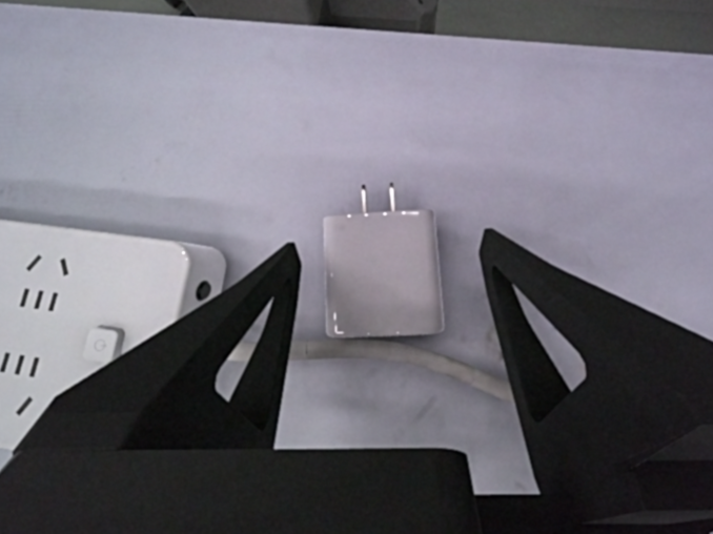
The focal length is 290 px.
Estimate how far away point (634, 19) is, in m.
0.89
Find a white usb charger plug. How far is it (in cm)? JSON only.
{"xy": [380, 300], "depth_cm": 11.1}
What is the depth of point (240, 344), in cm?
12.3
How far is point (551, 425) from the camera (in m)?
0.07
